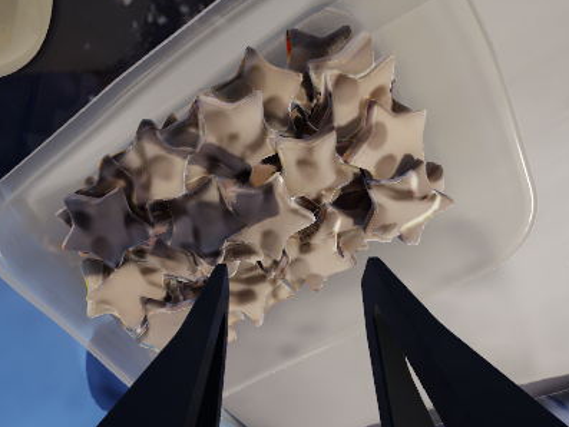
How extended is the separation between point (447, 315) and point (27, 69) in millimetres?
250

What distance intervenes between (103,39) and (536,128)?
19.8 cm

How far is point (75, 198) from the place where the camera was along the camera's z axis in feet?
0.47

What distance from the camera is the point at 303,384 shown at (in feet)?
0.76

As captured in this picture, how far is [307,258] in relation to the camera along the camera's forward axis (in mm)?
165

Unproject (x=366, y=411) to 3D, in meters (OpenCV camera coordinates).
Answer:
(0.054, 0.132, 0.243)

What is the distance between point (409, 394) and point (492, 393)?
39mm

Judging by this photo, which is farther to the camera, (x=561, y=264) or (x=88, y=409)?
(x=561, y=264)

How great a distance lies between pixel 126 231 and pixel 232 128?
59mm

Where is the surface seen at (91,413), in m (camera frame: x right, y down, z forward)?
(-0.093, 0.096, 0.168)

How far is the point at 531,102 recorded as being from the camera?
6.67 inches

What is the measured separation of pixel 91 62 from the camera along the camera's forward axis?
167mm

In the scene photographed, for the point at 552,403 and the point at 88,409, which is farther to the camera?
the point at 552,403

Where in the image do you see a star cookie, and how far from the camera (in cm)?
[251,207], 14.5 cm

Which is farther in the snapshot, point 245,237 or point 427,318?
point 245,237

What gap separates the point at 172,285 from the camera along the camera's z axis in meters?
0.18

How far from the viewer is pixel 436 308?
21.2cm

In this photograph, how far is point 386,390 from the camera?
0.10 metres
